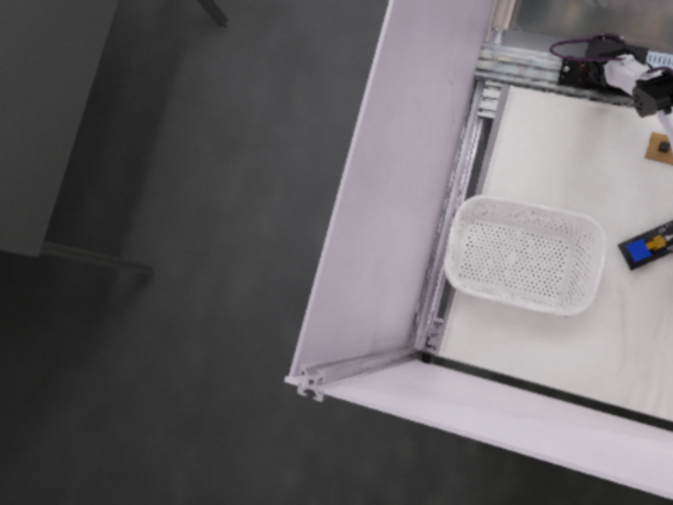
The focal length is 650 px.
depth of the pebble tester at (665, 243) (m) ... 1.5
length of the white plastic basket at (467, 223) (m) ... 0.4
estimated depth of the white plastic basket at (467, 223) (m) ... 1.6
